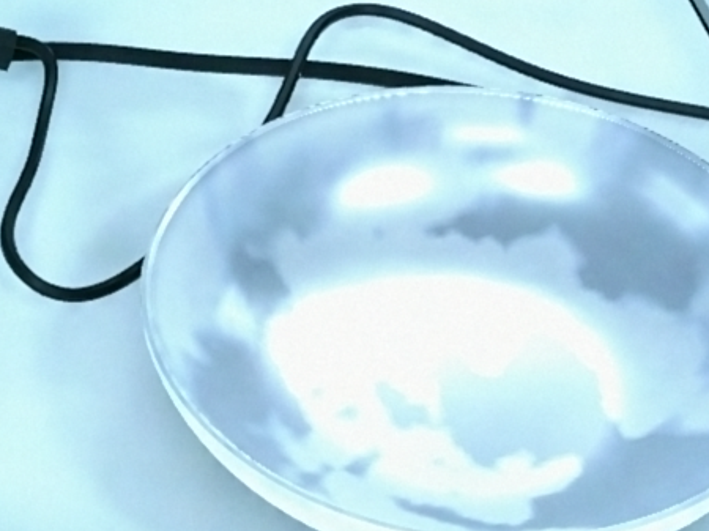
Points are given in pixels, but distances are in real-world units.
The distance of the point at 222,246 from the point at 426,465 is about 72 mm.
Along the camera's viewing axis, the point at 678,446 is 614 mm out.
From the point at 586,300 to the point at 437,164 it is 50 mm.
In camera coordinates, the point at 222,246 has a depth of 638 mm.
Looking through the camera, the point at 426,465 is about 612 mm away.
